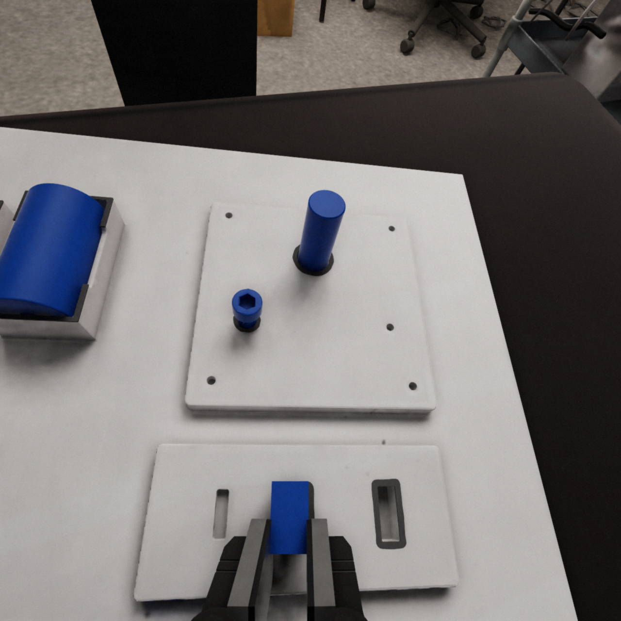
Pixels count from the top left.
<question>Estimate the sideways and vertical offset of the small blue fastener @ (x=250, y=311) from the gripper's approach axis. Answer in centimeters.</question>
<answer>left by 1.8 cm, then up by 7.6 cm</answer>
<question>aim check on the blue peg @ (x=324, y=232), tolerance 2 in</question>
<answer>no</answer>
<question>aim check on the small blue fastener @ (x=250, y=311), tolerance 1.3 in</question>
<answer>no</answer>
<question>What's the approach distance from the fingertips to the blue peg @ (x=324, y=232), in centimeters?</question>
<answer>5.3 cm</answer>
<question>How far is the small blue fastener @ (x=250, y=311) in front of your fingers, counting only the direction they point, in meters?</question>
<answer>0.043 m</answer>
